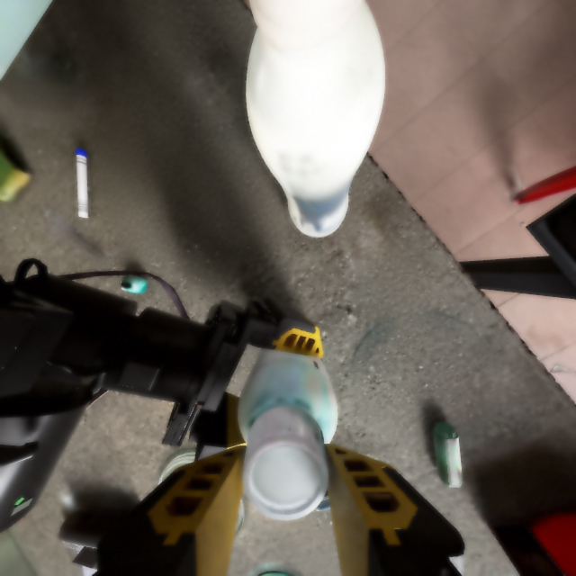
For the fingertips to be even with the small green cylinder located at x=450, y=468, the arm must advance 0.119m.
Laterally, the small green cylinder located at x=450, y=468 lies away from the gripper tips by 0.195m to the right.
